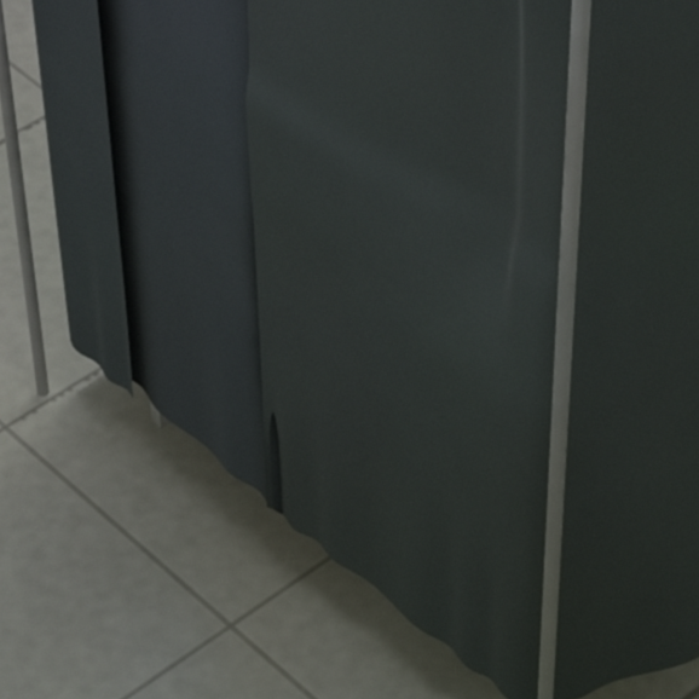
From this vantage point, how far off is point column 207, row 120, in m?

4.44 m.

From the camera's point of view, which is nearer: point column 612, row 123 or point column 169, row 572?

Point column 612, row 123.

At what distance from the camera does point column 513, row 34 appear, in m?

3.83 m.

